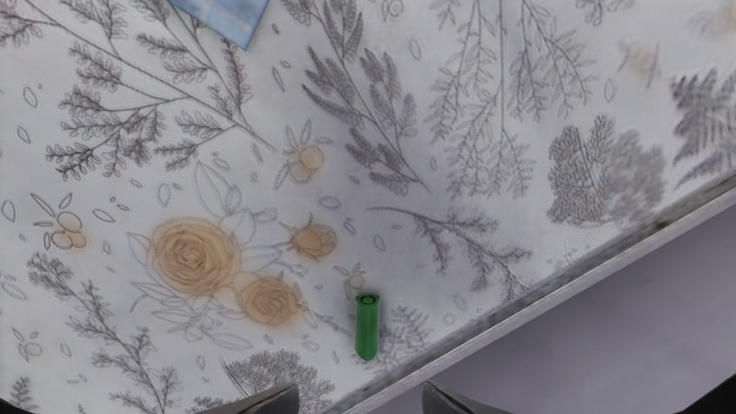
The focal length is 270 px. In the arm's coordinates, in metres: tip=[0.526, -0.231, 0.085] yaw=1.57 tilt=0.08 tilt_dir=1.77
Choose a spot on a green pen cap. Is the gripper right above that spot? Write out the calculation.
Green pen cap: pixel (361, 342)
Where the gripper would land: (357, 317)
Offset right in the image ~ 0.002 m
Offset up in the image ~ -0.011 m
Image right, in the arm's axes = (cos(yaw), sin(yaw)) = (cos(1.57), sin(1.57)) = (0.001, 1.000)
Image up, in the arm's axes = (-sin(yaw), cos(yaw)) = (-1.000, 0.001)
Move = offset right * image right + offset up * image up = 0.002 * (0.001, 1.000) + (-0.011) * (-1.000, 0.001) = (0.011, 0.002) m
Target = tip + move = (0.526, -0.231) + (0.011, 0.002) = (0.537, -0.229) m
Length of the move = sqrt(0.011**2 + 0.002**2) = 0.011 m
Lined up (within 0.02 m)? 0.011 < 0.02, so yes
